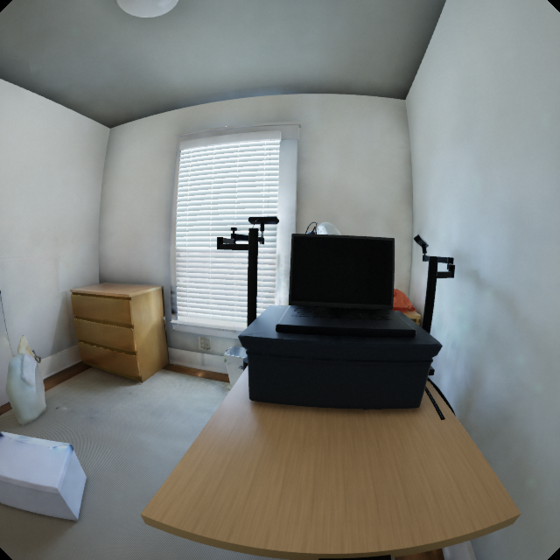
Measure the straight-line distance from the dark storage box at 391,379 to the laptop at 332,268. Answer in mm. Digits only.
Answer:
413
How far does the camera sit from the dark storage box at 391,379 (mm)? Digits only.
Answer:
559
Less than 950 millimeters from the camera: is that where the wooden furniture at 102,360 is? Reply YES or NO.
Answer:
NO
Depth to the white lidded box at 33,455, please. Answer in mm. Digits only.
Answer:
625
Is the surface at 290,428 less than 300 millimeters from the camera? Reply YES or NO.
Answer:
NO
